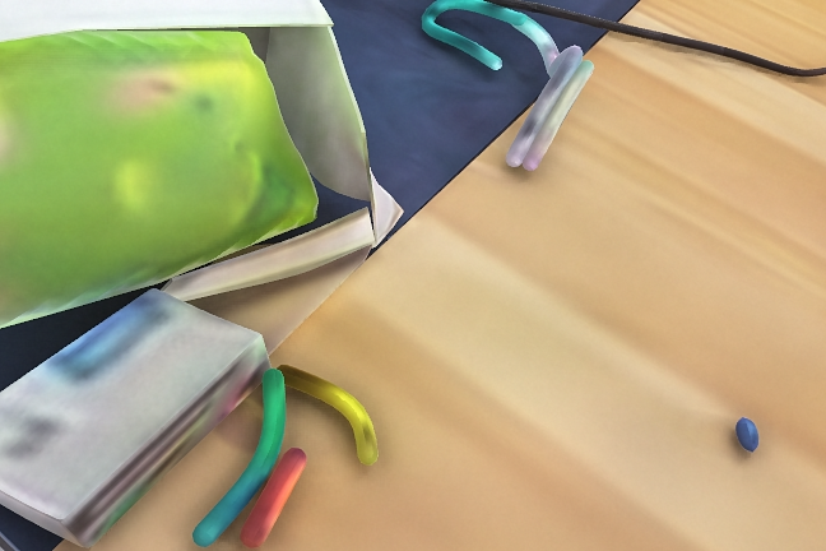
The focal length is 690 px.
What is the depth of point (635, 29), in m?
0.38
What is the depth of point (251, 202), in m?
0.23
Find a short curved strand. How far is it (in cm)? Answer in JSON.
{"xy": [309, 385], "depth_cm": 21.6}
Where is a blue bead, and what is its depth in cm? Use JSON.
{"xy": [750, 430], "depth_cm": 23.3}
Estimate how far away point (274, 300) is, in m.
0.24
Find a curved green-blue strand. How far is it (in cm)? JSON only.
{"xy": [274, 420], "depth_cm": 20.5}
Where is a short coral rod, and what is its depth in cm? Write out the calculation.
Pixel: (282, 472)
Endpoints: (246, 547), (301, 449)
Apparent span = √((301 − 246)² + (547 − 449)²) = 112 px
Physical span ≈ 3.0 cm
Depth = focal length × physical span ÷ apparent span = 690 × 3.0 ÷ 112 = 18.5 cm
